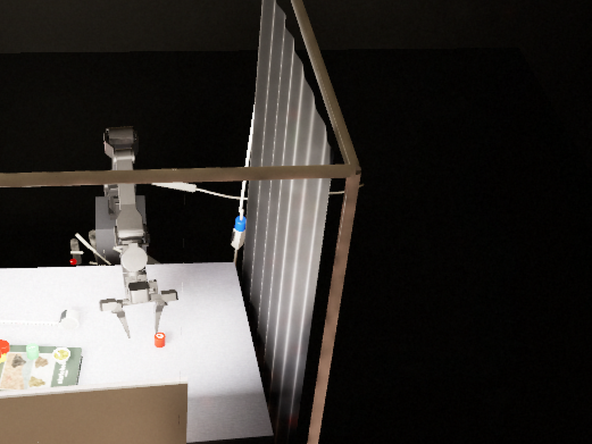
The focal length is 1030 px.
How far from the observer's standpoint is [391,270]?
3911 millimetres

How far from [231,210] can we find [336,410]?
1043mm

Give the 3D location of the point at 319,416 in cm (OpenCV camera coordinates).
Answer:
(4.8, 38.8, 207.1)

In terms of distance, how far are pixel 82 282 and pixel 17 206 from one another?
1.443 metres

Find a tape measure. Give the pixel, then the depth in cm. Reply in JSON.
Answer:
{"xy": [67, 324], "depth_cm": 254.0}

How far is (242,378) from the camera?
97.95 inches

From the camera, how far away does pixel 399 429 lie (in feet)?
11.000

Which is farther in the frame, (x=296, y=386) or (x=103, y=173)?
(x=296, y=386)

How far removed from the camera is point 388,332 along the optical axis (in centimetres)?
367.2

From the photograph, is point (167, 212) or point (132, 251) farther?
point (167, 212)

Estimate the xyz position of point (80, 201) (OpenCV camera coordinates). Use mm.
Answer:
(-853, -81, 4060)

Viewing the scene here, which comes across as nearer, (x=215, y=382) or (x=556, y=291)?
(x=215, y=382)

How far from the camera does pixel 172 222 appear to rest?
4.014m

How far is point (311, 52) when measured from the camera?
1.915 metres

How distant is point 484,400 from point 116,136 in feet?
5.366

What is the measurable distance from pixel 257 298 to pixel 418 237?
152.7cm

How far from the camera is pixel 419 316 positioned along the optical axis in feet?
12.284

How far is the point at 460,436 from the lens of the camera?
3354 mm
